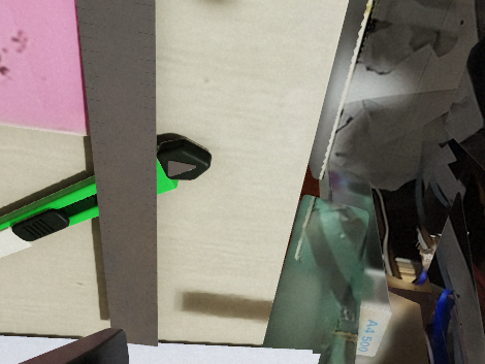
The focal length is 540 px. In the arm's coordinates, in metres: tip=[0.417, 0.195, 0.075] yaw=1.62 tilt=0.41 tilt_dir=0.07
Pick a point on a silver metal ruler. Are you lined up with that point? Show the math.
Silver metal ruler: pixel (129, 257)
Going straight down, the gripper lands at: (307, 84)
Gap right in the image ≈ -0.086 m
Gap up in the image ≈ -0.089 m
Image right, in the arm's axes = (cos(yaw), sin(yaw)) = (cos(1.62), sin(1.62)) = (-0.049, 0.999)
Image up, in the arm's axes = (-sin(yaw), cos(yaw)) = (-0.999, -0.049)
Move = gap right * image right + gap up * image up = -0.086 * (-0.049, 0.999) + (-0.089) * (-0.999, -0.049) = (0.093, -0.082) m
New position = tip + move = (0.417, 0.195) + (0.093, -0.082) = (0.510, 0.113) m
Distance to move = sqrt(0.093^2 + (-0.082)^2) = 0.124 m
Lined up (within 0.02 m)? 0.124 >= 0.02, so no
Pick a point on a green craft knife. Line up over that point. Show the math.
Green craft knife: pixel (50, 217)
Going straight down, the gripper lands at: (307, 84)
Gap right in the image ≈ -0.115 m
Gap up in the image ≈ -0.060 m
Image right, in the arm's axes = (cos(yaw), sin(yaw)) = (cos(1.62), sin(1.62)) = (-0.049, 0.999)
Image up, in the arm's axes = (-sin(yaw), cos(yaw)) = (-0.999, -0.049)
Move = gap right * image right + gap up * image up = -0.115 * (-0.049, 0.999) + (-0.060) * (-0.999, -0.049) = (0.066, -0.112) m
New position = tip + move = (0.417, 0.195) + (0.066, -0.112) = (0.483, 0.083) m
Distance to move = sqrt(0.066^2 + (-0.112)^2) = 0.130 m
Lined up already (within 0.02 m)? 0.130 >= 0.02, so no
